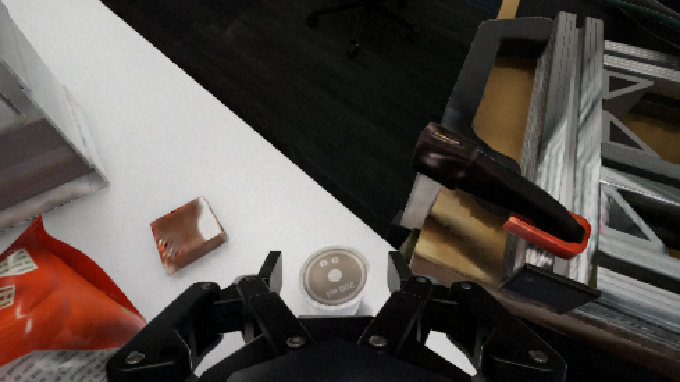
- pixel (106, 278) range from camera: 225 mm
- the dark grey chair at (412, 38) depth: 1688 mm
- pixel (79, 300) camera distance: 195 mm
- pixel (88, 247) compared to pixel (43, 325), nearer: pixel (43, 325)
- camera range to pixel (345, 284): 216 mm
- sensor-to-pixel (98, 377) distance: 165 mm
- pixel (210, 178) z distance from camera: 317 mm
- the dark grey chair at (412, 38) distance from pixel (98, 377): 1792 mm
